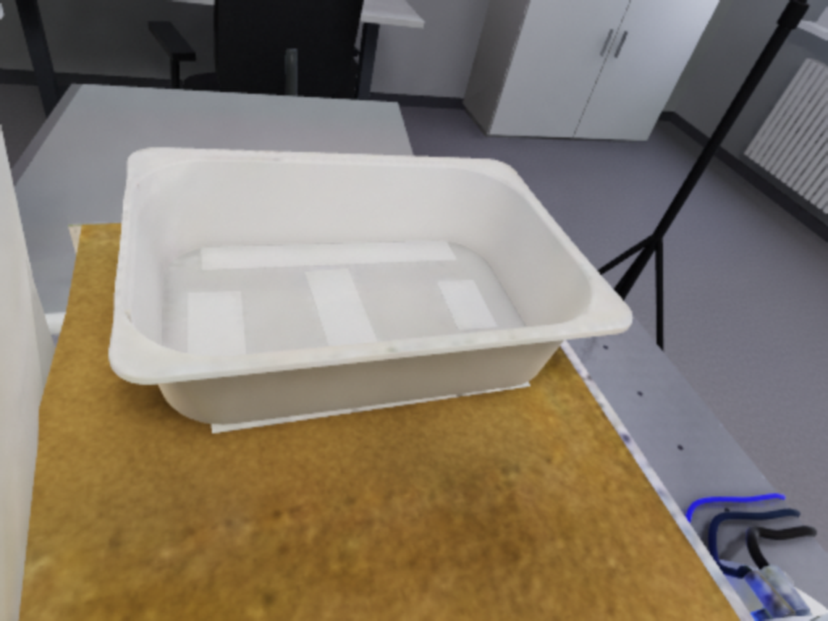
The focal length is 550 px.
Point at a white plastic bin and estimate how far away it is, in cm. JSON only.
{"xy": [232, 296], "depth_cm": 54.2}
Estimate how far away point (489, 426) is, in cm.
49.3
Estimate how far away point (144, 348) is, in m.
0.36
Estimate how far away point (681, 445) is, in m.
0.79
